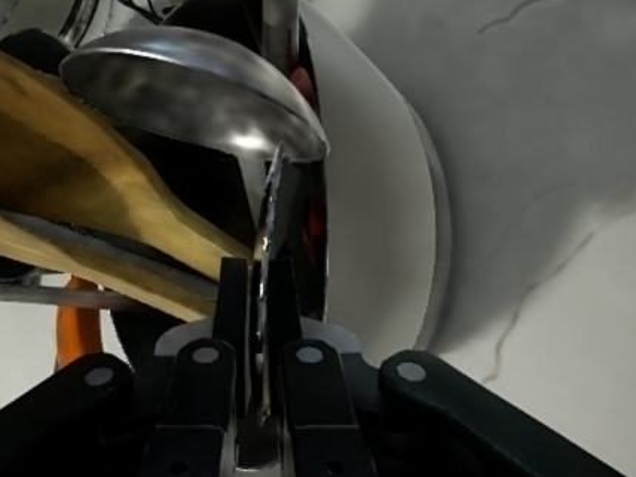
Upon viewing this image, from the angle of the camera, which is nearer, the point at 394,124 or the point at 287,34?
the point at 287,34

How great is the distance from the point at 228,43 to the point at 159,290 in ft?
0.384

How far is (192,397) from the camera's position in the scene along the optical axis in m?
0.103

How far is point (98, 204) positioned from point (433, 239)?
17.1 centimetres

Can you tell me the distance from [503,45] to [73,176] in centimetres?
25.3

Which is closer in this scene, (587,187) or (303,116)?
(303,116)

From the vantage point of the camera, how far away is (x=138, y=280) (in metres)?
0.209

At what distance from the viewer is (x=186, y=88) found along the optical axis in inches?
6.45

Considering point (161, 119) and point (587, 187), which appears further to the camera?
point (587, 187)

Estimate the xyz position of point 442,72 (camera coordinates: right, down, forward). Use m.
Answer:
(0.071, -0.096, 0.348)

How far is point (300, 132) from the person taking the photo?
0.159 meters

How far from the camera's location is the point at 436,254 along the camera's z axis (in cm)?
30.3

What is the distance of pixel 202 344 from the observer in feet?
0.381

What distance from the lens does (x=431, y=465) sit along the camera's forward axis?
0.402 ft

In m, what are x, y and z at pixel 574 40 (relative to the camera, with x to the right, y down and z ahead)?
(0.130, -0.101, 0.315)

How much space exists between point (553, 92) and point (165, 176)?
0.204 meters

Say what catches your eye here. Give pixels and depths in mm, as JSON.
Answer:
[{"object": "round black wire holder", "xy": [128, 3], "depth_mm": 367}, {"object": "steel ladle", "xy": [159, 91], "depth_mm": 163}]

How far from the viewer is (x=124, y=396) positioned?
0.344 feet
